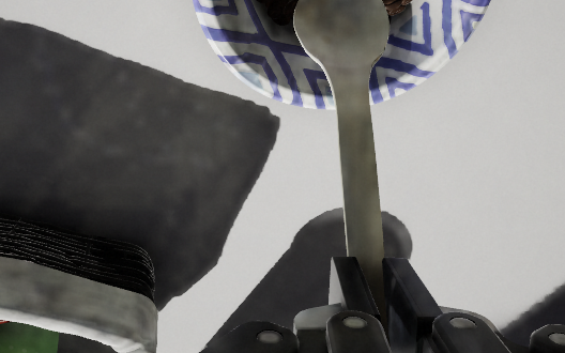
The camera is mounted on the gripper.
Of the spoon at x=354, y=32 and point x=187, y=348, the one farther from the camera is point x=187, y=348.
Measured from the camera, point x=72, y=238 sits behind point x=353, y=6 by 0.175 m.
From the viewpoint of this photo, point x=225, y=290 is 0.455 m away.
Seen from the camera, point x=408, y=73 lies at a depth of 0.313 m.
Point x=13, y=147 lies at roughly 0.372 m from the camera.
